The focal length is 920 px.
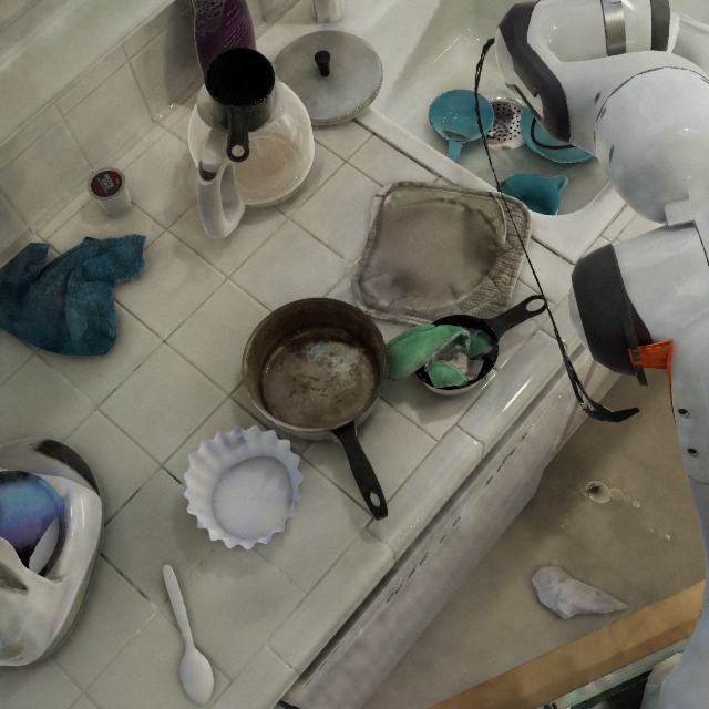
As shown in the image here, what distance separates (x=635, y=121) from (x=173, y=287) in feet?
2.032

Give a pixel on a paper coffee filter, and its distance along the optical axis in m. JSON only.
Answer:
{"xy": [217, 491], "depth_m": 1.033}

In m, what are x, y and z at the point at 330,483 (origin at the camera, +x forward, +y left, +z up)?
(1.031, 0.027, -0.144)

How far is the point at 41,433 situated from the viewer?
107.9 cm

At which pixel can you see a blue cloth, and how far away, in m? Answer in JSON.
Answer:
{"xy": [28, 291], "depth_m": 1.128}

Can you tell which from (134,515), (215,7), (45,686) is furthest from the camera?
(215,7)

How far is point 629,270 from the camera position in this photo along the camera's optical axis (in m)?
0.718

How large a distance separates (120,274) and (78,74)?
50.4 cm

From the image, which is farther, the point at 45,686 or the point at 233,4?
the point at 233,4

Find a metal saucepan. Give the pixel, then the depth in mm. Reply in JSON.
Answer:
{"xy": [329, 356], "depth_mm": 1092}

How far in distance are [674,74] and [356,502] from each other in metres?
0.540

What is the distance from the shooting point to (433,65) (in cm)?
147.8

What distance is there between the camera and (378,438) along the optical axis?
3.439ft

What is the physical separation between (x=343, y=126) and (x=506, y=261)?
11.68 inches

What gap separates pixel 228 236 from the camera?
1.172 m

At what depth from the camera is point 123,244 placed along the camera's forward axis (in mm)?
1145

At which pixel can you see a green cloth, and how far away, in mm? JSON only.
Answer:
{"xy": [425, 346], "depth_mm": 1024}

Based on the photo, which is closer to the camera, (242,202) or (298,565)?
(298,565)

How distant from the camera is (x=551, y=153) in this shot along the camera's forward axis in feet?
4.617

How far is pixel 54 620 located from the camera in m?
0.950

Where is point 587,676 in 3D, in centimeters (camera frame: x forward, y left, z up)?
(108.8, -27.5, -37.9)
